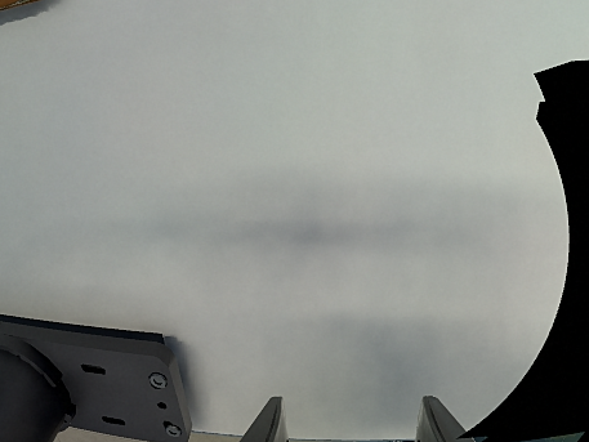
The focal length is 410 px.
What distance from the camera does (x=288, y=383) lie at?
206 millimetres

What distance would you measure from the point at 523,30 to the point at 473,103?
3.8cm

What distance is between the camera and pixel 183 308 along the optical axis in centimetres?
19.1

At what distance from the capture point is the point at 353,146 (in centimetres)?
15.7

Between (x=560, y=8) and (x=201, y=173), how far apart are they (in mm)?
162

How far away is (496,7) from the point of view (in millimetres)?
131

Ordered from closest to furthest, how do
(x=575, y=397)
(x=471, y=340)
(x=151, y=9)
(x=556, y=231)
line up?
(x=575, y=397), (x=151, y=9), (x=556, y=231), (x=471, y=340)

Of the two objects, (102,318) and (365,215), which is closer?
(365,215)

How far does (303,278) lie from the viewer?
181 mm

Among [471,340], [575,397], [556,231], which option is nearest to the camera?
[575,397]

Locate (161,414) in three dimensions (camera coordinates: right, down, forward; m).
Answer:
(-0.072, 0.100, 0.193)

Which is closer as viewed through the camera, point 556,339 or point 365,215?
point 556,339

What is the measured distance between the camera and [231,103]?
0.154 metres

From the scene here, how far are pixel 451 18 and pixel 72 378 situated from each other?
244mm

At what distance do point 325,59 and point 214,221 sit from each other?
7.9 centimetres

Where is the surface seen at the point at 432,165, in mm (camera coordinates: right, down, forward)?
(54, -23, 157)

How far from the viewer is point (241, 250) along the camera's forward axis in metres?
0.177

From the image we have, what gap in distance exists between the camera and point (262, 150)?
16.0cm

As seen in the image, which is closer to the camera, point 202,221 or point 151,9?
point 151,9

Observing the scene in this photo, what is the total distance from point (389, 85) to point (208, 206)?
8.7 cm

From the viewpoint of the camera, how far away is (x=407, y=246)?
171mm

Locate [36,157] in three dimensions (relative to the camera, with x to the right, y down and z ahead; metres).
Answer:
(-0.120, -0.031, 0.166)

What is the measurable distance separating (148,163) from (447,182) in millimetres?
123
